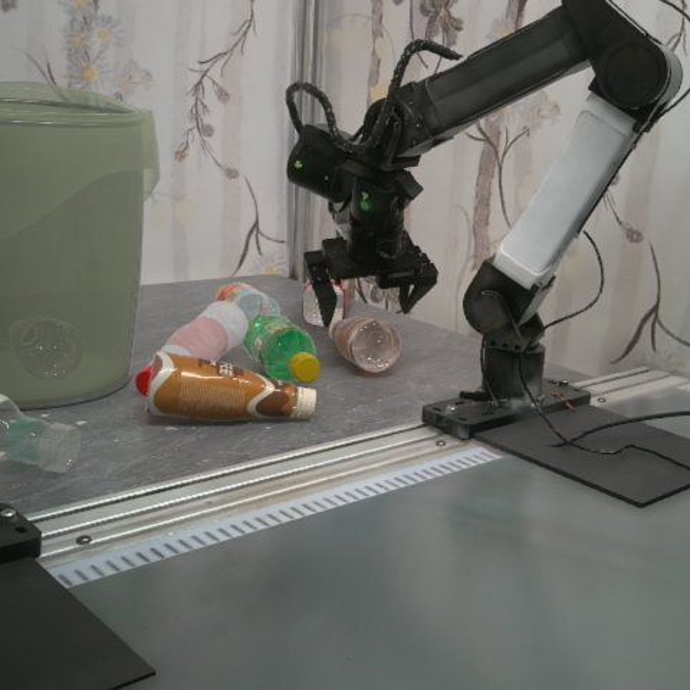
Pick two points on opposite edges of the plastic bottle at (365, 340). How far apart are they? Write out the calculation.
True span ≈ 5.9 cm
Endpoints: (359, 367), (371, 317)
Span in pixels = √((371 − 359)² + (367 − 317)²) = 51 px
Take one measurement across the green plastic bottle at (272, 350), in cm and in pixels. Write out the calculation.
True span ≈ 5.9 cm
Endpoints: (260, 366), (294, 325)
Span in pixels = √((294 − 260)² + (366 − 325)²) = 53 px
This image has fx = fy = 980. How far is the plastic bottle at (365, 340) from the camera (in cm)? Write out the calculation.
Distance from the camera = focal length × true span ÷ span in pixels = 980 × 5.9 ÷ 51 = 113.4 cm
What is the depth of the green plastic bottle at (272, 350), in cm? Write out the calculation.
Distance from the camera = focal length × true span ÷ span in pixels = 980 × 5.9 ÷ 53 = 109.1 cm
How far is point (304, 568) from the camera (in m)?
0.68
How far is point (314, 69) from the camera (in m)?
1.68
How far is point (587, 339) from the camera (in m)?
1.37
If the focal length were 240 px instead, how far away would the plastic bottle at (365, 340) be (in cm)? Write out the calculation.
Distance from the camera = focal length × true span ÷ span in pixels = 240 × 5.9 ÷ 51 = 27.8 cm
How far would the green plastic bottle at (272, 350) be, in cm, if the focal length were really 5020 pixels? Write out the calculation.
Distance from the camera = focal length × true span ÷ span in pixels = 5020 × 5.9 ÷ 53 = 558.8 cm
